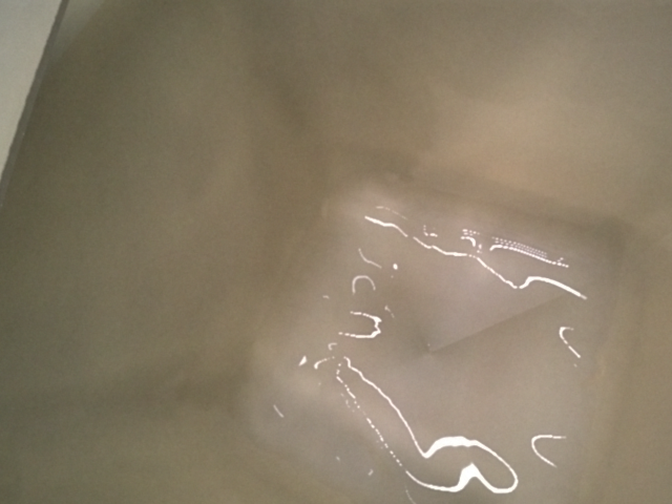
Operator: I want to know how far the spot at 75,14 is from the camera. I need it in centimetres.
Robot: about 8.4 cm
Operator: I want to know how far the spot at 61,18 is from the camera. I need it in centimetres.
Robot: about 6.9 cm
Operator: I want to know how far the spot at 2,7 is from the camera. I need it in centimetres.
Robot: about 6.9 cm
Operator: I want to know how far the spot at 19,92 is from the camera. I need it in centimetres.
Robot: about 6.2 cm
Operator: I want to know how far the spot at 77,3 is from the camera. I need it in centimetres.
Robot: about 8.4 cm
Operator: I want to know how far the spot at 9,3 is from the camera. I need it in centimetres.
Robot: about 7.0 cm
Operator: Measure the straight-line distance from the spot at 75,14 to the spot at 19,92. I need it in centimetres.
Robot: about 3.1 cm
